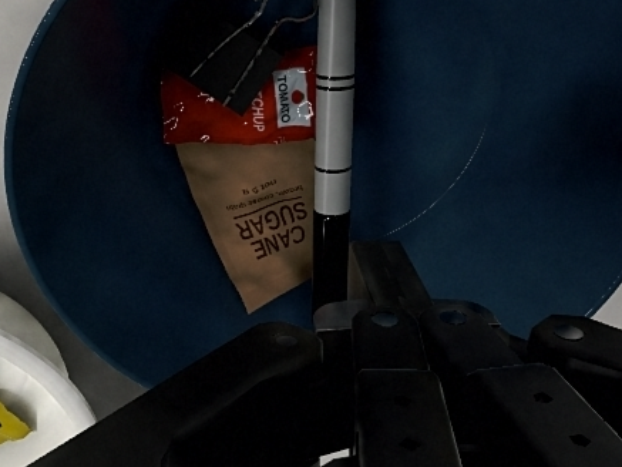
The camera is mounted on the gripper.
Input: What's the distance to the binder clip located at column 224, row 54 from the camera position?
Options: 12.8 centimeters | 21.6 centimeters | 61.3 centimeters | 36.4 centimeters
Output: 21.6 centimeters
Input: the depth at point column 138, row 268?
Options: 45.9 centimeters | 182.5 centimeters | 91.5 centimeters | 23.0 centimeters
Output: 23.0 centimeters
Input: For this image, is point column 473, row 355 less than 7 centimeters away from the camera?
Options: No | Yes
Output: No
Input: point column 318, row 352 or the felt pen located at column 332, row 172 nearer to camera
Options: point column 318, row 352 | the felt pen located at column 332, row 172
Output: point column 318, row 352
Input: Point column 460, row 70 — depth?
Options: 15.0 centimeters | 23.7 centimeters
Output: 23.7 centimeters
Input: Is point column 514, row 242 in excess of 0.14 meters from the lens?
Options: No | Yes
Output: Yes
